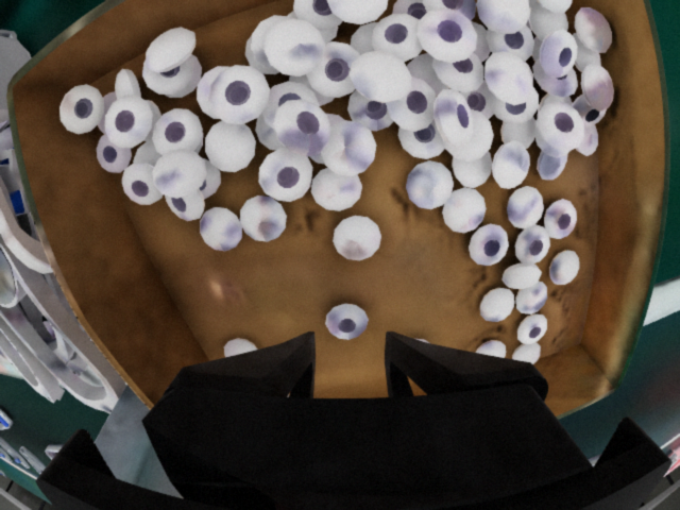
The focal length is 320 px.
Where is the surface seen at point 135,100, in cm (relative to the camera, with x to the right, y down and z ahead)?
(-6.9, -5.2, 8.4)

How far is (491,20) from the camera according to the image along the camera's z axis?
76 mm

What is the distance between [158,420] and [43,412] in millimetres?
411

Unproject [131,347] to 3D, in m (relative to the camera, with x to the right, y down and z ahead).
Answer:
(-0.080, 0.036, 0.102)

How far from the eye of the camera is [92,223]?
99 millimetres

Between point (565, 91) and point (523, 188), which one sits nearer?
point (565, 91)

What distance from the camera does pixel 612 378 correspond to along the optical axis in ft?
0.412

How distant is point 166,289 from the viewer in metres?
0.140

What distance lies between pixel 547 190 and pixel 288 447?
142 mm

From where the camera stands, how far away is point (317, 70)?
0.088 metres

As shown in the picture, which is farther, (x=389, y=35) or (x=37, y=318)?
(x=37, y=318)

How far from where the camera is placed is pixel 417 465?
1.44 inches

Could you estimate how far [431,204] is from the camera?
4.66 inches

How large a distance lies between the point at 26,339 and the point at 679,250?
0.447 m

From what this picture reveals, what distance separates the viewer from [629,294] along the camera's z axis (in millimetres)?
109

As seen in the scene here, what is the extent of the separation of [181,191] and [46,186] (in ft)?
0.177

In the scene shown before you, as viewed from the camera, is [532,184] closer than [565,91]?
No
